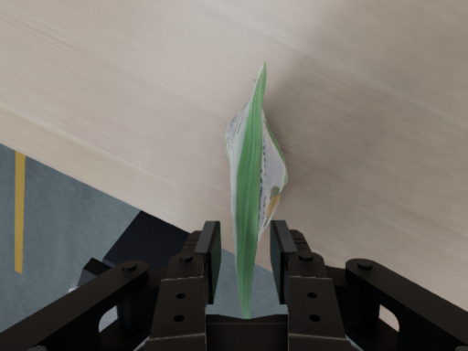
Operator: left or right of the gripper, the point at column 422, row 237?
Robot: right
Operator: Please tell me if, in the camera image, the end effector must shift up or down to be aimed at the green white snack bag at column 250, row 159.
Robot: up
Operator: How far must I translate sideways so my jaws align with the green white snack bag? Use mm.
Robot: right 2mm
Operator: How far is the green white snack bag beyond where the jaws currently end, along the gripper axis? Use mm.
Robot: around 8mm
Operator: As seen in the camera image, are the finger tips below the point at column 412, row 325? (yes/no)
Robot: no
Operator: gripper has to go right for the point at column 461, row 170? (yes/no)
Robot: yes
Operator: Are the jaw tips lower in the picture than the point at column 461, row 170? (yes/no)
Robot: yes
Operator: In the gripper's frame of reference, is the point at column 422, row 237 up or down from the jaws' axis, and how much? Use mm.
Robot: down 65mm
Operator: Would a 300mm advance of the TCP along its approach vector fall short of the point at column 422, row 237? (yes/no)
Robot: no
